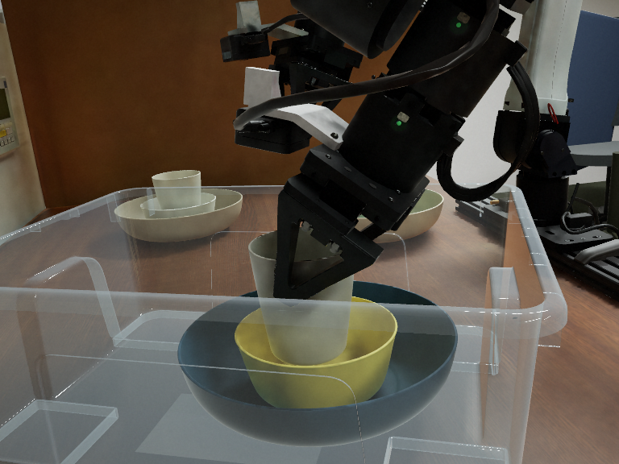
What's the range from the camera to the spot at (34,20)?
~106.6 centimeters
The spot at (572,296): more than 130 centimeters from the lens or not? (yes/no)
no
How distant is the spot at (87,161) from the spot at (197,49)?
~31.9 centimeters
